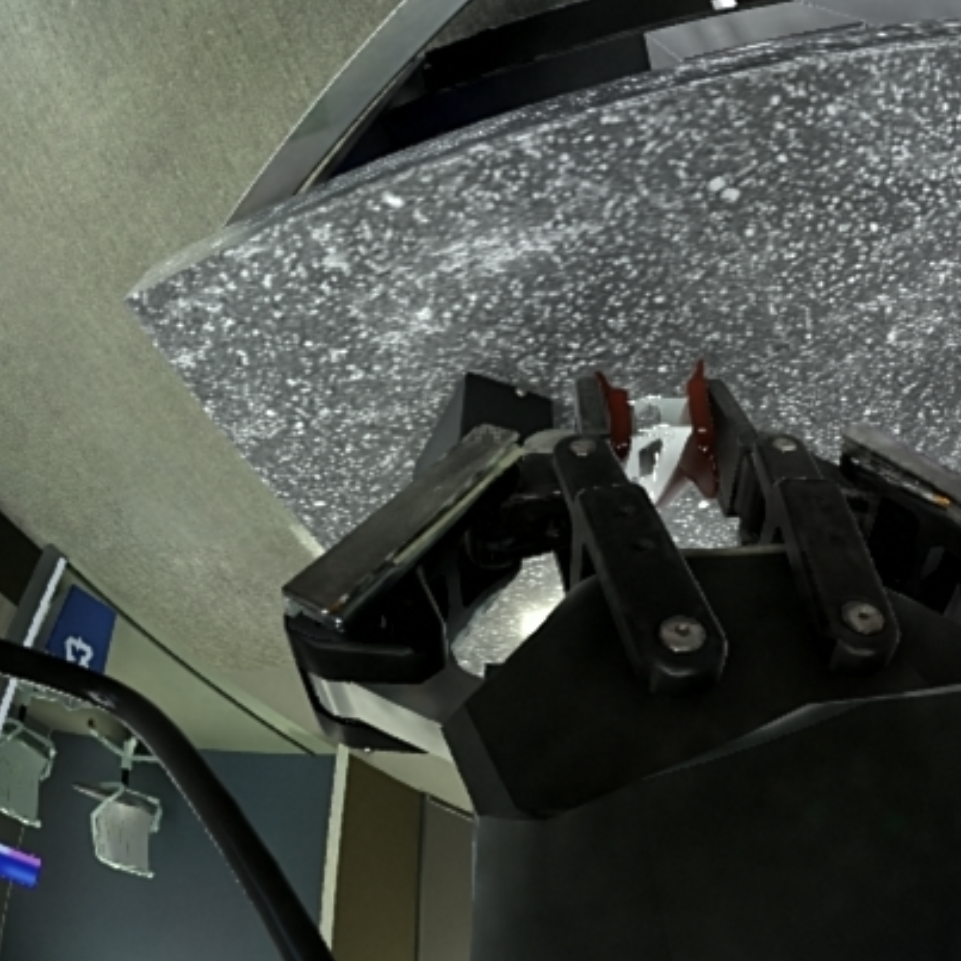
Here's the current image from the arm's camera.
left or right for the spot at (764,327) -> Right.
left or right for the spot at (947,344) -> Right.
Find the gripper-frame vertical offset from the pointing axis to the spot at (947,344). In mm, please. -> Down: 12 mm.
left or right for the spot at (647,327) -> Right.
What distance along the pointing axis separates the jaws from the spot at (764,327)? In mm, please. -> 93 mm.
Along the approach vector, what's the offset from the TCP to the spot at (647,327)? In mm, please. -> 92 mm.
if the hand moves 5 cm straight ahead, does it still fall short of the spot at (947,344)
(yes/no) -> Yes.
